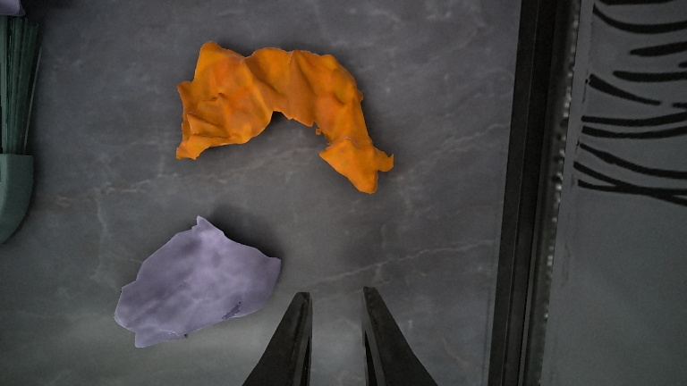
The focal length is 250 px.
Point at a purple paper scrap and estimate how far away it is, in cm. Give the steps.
Position in the image: (203, 297)
Edges: (135, 340), (248, 246)
Size in pixels = √((248 - 135)² + (340 - 246)²) = 147 px
Real size ≈ 6.2 cm
Distance from the camera = focal length × real size / size in pixels = 250 × 6.2 / 147 = 10.5 cm
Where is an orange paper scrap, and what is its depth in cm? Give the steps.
Position in the image: (241, 96)
Edges: (179, 93), (365, 127)
Size in pixels = √((365 - 179)² + (127 - 93)²) = 189 px
Real size ≈ 8.3 cm
Distance from the camera = focal length × real size / size in pixels = 250 × 8.3 / 189 = 11.0 cm
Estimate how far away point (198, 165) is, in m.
0.12
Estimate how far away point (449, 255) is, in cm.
12.3
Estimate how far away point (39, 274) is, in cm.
12.4
